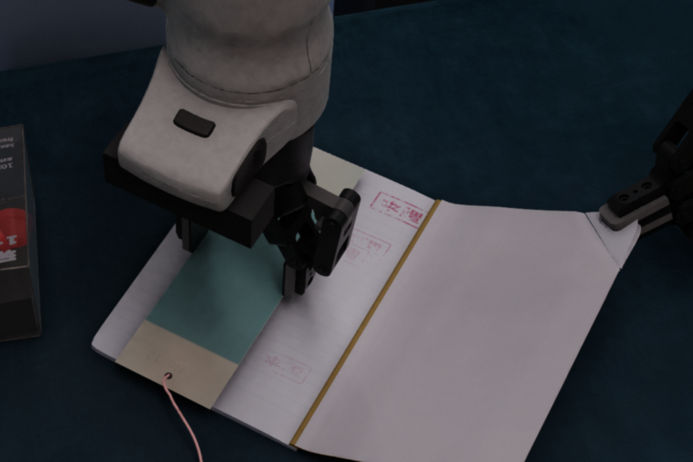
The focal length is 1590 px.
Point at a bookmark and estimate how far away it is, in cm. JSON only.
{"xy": [219, 299], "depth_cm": 98.4}
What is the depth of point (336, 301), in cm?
100.0
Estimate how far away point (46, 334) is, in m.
0.989
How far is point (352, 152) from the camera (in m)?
1.086
